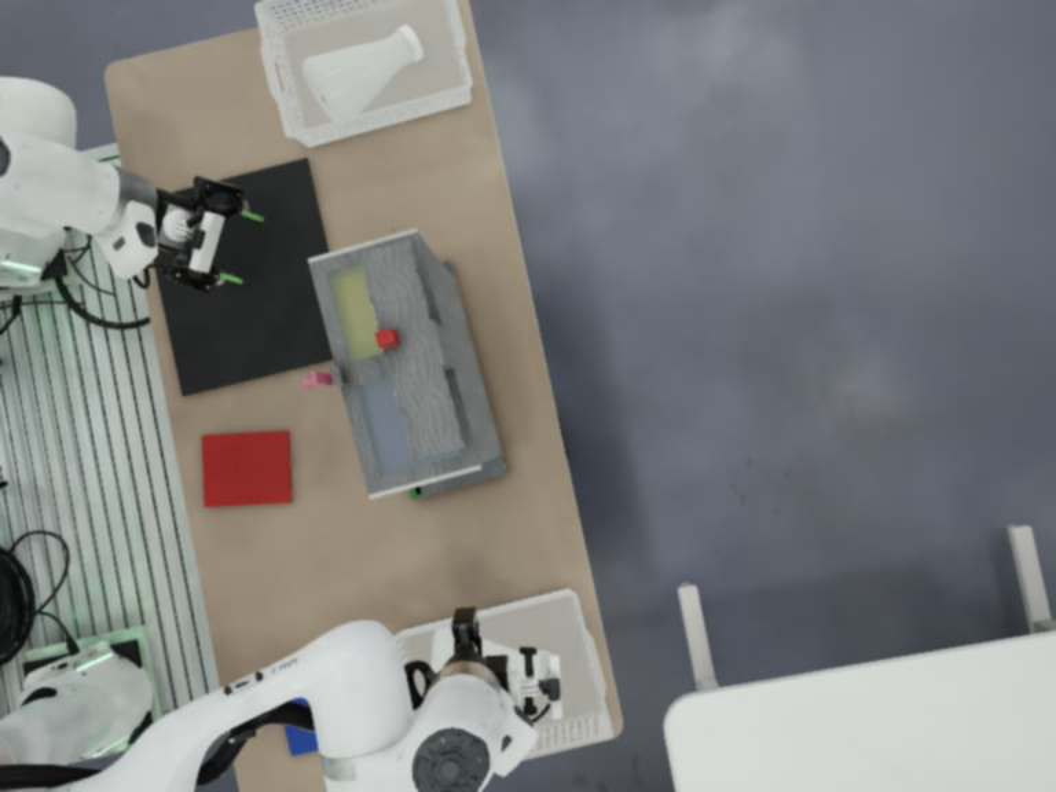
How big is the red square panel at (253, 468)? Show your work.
Actual size ≈ 13.7 cm
Endpoints: (203, 471), (290, 466)
Size in pixels = √((290 - 203)² + (471 - 466)²) = 87 px
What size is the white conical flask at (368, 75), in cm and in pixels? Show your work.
Actual size ≈ 15.7 cm
Endpoints: (312, 92), (411, 63)
Size in pixels = √((411 - 312)² + (92 - 63)²) = 103 px
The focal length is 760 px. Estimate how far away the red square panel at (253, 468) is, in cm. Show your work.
Depth = focal length · actual size / size in pixels = 760 · 13.7 / 87 = 119.7 cm
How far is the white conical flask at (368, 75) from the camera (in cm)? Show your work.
Depth = focal length · actual size / size in pixels = 760 · 15.7 / 103 = 115.8 cm
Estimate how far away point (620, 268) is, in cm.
206.0
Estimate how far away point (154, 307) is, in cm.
119.6
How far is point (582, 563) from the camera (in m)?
1.14
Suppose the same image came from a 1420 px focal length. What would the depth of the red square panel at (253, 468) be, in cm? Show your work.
Depth = focal length · actual size / size in pixels = 1420 · 13.7 / 87 = 223.6 cm
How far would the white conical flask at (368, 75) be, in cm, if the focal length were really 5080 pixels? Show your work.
Depth = focal length · actual size / size in pixels = 5080 · 15.7 / 103 = 774.3 cm
